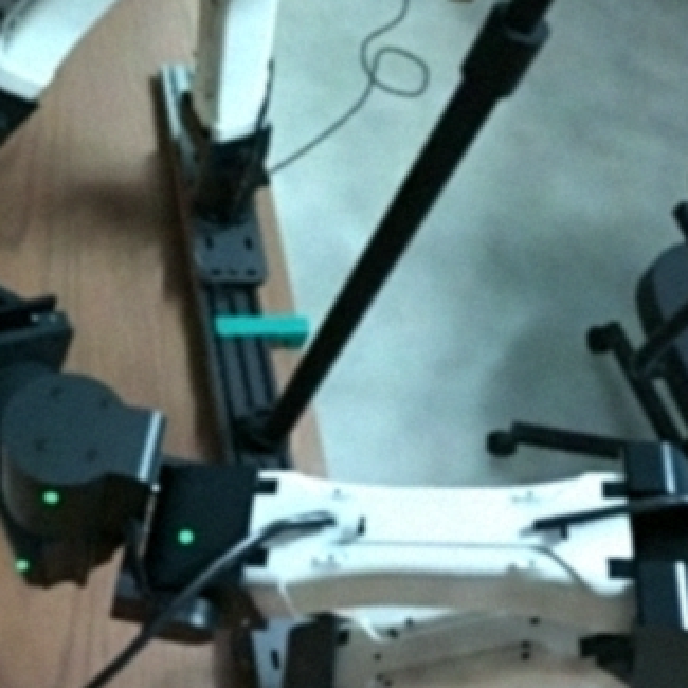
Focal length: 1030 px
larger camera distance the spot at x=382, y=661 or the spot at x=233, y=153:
The spot at x=233, y=153
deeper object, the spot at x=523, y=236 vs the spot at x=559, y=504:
The spot at x=523, y=236
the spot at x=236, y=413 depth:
36.8 inches
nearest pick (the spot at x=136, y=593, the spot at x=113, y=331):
The spot at x=136, y=593
